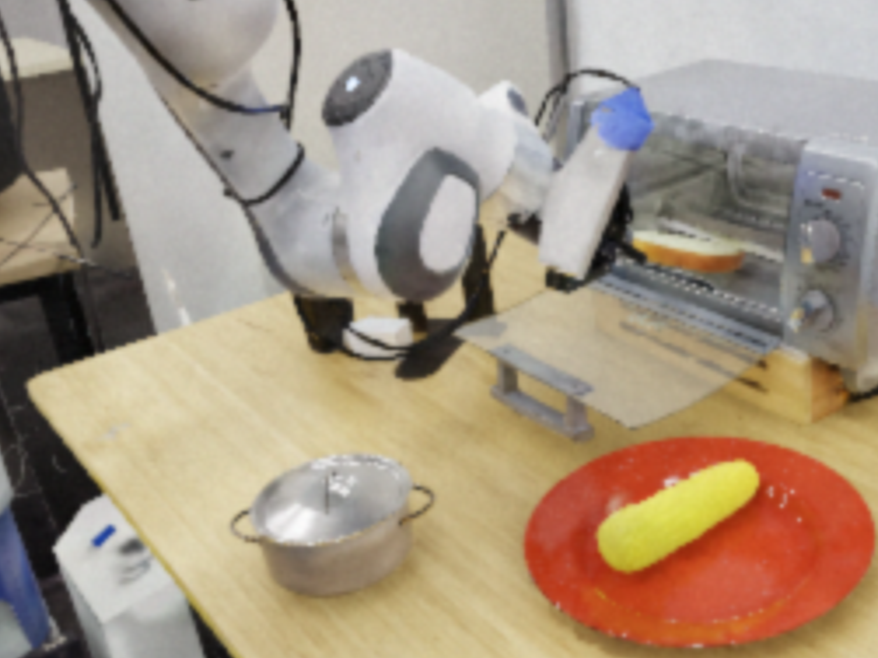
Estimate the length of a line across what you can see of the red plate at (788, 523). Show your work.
Physical size ≈ 25.2 cm
Edges: (524, 542), (873, 542)
Apparent size = 873 − 524 = 349 px
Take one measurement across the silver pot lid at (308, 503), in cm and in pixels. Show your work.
Physical size ≈ 12.1 cm
Edges: (252, 518), (412, 478)
Apparent size = √((412 − 252)² + (518 − 478)²) = 165 px
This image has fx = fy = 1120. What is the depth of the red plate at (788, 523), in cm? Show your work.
Distance = focal length × physical size ÷ apparent size = 1120 × 25.2 ÷ 349 = 80.9 cm
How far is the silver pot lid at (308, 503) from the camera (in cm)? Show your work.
Distance = focal length × physical size ÷ apparent size = 1120 × 12.1 ÷ 165 = 82.1 cm
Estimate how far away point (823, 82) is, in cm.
109.5
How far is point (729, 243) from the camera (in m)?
1.164
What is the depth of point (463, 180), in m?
0.817
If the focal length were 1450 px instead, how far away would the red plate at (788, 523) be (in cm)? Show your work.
Distance = focal length × physical size ÷ apparent size = 1450 × 25.2 ÷ 349 = 104.7 cm
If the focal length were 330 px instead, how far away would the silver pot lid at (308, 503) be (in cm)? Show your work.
Distance = focal length × physical size ÷ apparent size = 330 × 12.1 ÷ 165 = 24.2 cm
